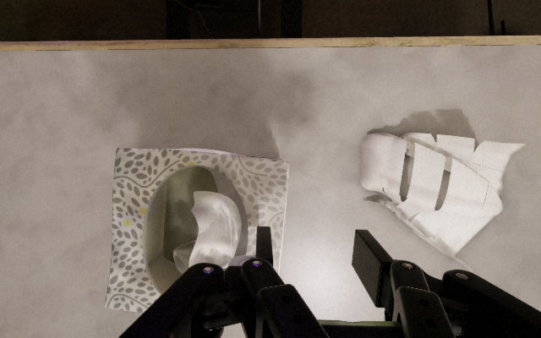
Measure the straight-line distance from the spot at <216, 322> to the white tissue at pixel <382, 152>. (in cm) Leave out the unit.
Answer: 24.0
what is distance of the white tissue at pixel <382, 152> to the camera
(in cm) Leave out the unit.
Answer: 29.6
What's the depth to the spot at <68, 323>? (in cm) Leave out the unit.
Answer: 32.6
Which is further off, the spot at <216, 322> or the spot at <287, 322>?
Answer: spot at <216, 322>
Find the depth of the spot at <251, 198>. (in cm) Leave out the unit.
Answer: 19.1
